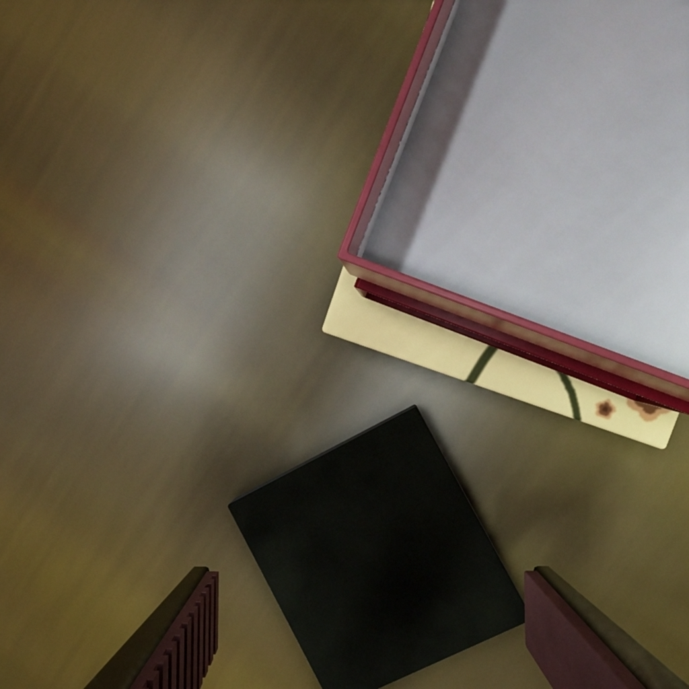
The surface at <279, 108> has a depth from the camera of 0.163 m.
Of the surface at <325, 14> and the surface at <620, 424>, the one farther from the camera is the surface at <325, 14>.
The depth of the surface at <160, 450> is 0.170 m.
The black insert card at <384, 607> and the surface at <279, 108> are 0.183 m apart.
